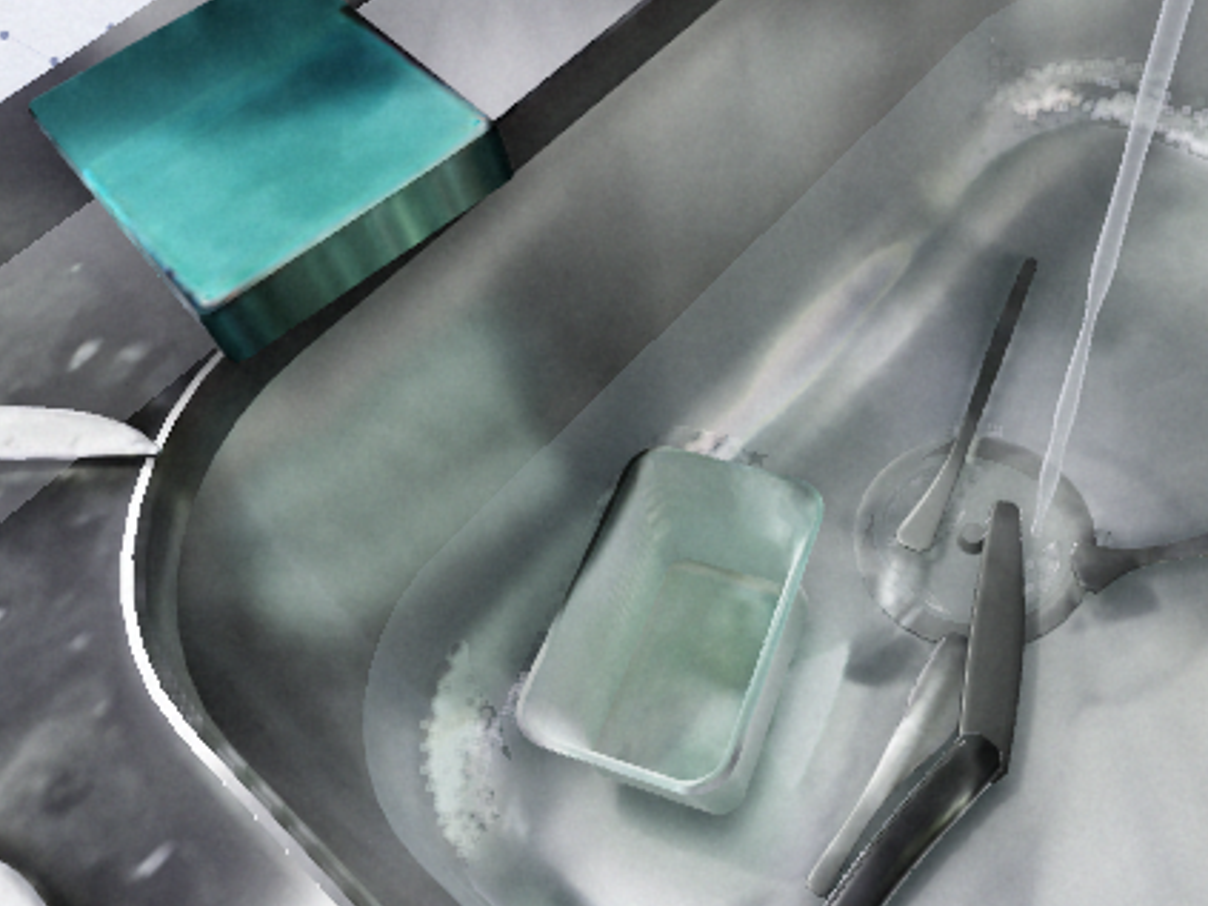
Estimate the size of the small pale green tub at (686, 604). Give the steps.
True span: about 10.6 cm
Opposite edges: (619, 782), (729, 460)
Span in the image = sqrt((729 - 619)^2 + (782 - 460)^2) = 340 px
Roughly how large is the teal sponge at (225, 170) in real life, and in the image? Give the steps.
True span: about 8.5 cm
Opposite edges: (128, 237), (405, 49)
Span in the image = sqrt((405 - 128)^2 + (237 - 49)^2) = 335 px
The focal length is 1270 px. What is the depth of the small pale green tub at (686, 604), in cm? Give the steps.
Distance = focal length * true span / span in the image = 1270 * 10.6 / 340 = 39.6 cm
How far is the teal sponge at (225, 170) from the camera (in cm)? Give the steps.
Distance = focal length * true span / span in the image = 1270 * 8.5 / 335 = 32.2 cm
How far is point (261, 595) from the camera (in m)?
0.324
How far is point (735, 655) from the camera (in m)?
0.422
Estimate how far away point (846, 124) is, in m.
0.475
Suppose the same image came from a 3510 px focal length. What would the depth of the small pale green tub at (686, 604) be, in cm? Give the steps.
Distance = focal length * true span / span in the image = 3510 * 10.6 / 340 = 109.4 cm
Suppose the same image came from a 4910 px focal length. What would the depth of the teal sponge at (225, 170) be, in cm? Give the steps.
Distance = focal length * true span / span in the image = 4910 * 8.5 / 335 = 124.6 cm
